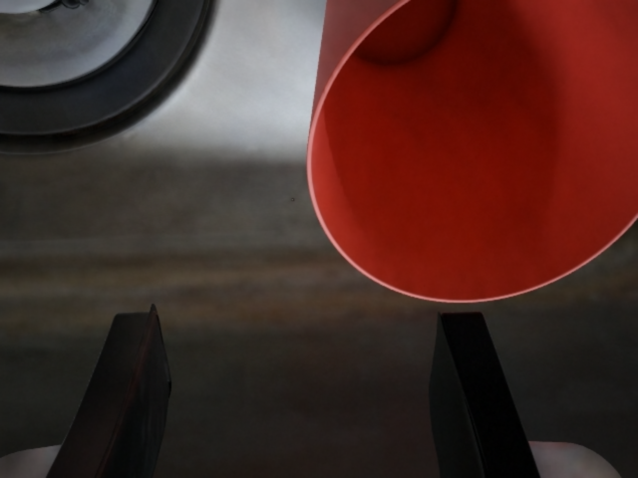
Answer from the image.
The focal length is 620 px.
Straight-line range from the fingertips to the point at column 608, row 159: 11.0 cm.
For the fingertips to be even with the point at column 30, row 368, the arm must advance 13.1 cm.
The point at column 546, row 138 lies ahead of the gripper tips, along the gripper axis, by 9.9 cm.
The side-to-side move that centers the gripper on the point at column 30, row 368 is 13.8 cm to the left.
